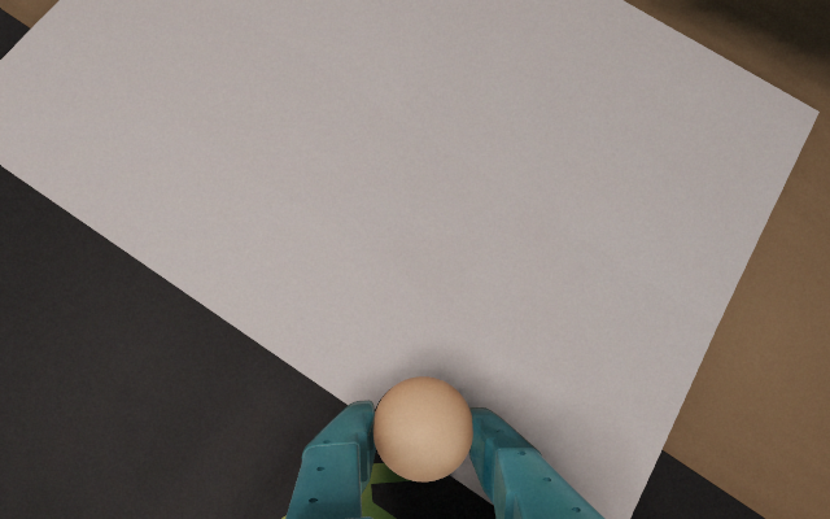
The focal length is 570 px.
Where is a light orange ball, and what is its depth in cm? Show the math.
Location: (419, 449)
Endpoints: (423, 376), (423, 481)
Size in pixels = 481 − 376 = 105 px
Real size ≈ 2.5 cm
Depth = focal length × real size / size in pixels = 570 × 2.5 / 105 = 13.6 cm
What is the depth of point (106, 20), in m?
0.24
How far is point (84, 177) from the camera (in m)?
0.22
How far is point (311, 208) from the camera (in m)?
0.22
